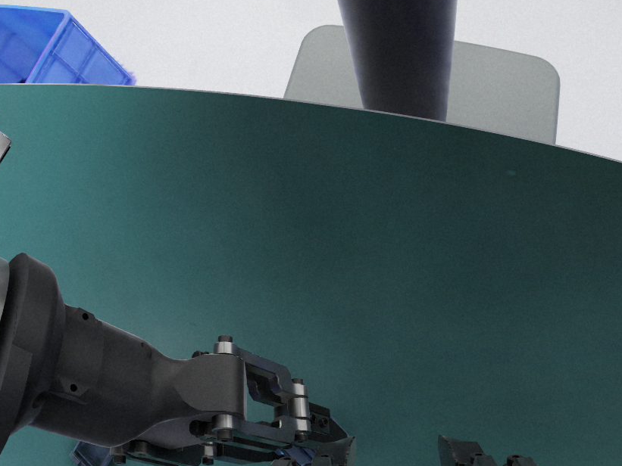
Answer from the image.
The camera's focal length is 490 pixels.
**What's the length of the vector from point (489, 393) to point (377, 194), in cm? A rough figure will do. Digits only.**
16

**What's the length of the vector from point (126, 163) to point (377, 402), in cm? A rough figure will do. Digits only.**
28

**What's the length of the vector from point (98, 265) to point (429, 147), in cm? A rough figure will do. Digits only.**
28

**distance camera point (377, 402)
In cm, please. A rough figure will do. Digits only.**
30

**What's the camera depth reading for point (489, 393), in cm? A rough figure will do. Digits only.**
29

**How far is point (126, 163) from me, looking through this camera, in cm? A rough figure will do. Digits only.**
39

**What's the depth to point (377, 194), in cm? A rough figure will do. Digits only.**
34

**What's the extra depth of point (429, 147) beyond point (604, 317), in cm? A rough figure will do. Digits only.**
5

